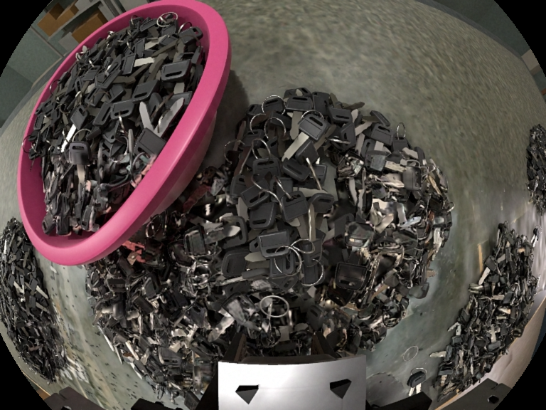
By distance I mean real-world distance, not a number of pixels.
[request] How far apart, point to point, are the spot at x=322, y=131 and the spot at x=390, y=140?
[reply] 9.0 centimeters
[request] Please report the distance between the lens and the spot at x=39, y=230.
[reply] 11.8 centimeters
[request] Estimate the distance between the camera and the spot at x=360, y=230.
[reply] 16.4 centimeters
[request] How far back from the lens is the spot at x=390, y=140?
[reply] 19.8 centimeters
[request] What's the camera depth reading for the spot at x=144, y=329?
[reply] 16.9 centimeters
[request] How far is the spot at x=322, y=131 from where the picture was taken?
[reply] 17.3 centimeters
